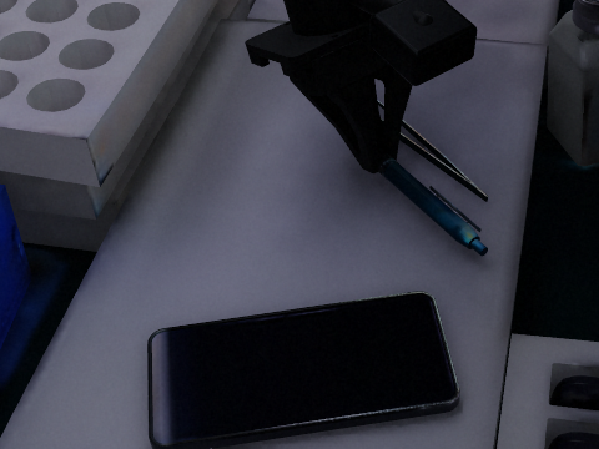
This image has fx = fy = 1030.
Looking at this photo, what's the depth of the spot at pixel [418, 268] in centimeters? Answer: 60.9
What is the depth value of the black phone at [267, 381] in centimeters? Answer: 55.0
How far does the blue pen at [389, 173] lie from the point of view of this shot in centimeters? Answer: 64.1
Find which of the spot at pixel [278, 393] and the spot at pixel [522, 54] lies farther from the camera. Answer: spot at pixel [522, 54]
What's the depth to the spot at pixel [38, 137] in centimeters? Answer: 60.3
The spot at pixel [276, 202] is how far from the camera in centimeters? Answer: 65.9
